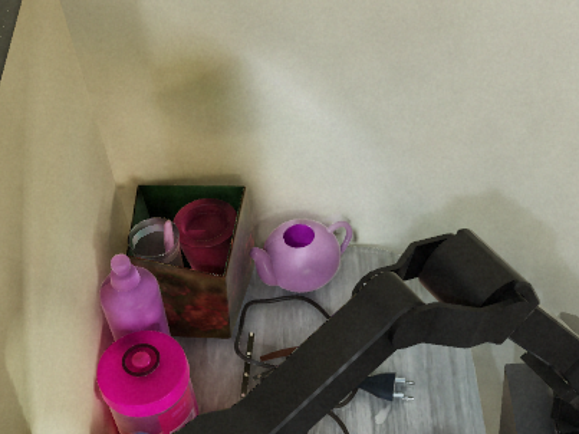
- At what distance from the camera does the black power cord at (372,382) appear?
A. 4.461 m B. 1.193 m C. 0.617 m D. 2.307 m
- B.
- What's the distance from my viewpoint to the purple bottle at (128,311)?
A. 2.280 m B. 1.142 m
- B.
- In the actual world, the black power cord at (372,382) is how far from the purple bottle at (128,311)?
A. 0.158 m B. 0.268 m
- B.
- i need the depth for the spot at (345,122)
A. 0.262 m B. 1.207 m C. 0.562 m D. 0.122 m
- B.
